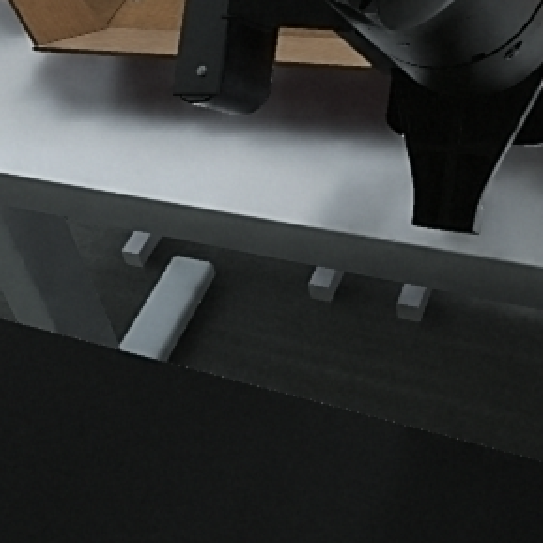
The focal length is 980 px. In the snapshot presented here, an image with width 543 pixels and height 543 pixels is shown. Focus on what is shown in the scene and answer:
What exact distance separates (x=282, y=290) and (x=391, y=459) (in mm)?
1082

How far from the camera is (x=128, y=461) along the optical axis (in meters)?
0.324

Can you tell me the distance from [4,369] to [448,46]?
0.660 ft

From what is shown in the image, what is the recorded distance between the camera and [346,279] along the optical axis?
1.387 m

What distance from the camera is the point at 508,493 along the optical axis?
0.298 m

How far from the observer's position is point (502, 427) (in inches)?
47.06

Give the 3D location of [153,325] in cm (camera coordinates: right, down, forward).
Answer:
(-16.3, 7.4, 134.5)

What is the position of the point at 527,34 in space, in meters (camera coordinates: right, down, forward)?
(0.071, -0.066, 0.277)

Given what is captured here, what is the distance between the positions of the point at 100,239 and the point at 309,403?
1.230 m

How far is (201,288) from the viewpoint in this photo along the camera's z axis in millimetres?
1391

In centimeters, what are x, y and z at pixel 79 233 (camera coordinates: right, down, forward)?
(-30.5, -6.0, 153.9)

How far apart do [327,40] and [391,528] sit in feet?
0.879

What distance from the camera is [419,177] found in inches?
12.90

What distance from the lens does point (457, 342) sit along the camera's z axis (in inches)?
50.63

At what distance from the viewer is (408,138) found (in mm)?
326

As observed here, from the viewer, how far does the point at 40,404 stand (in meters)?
0.345
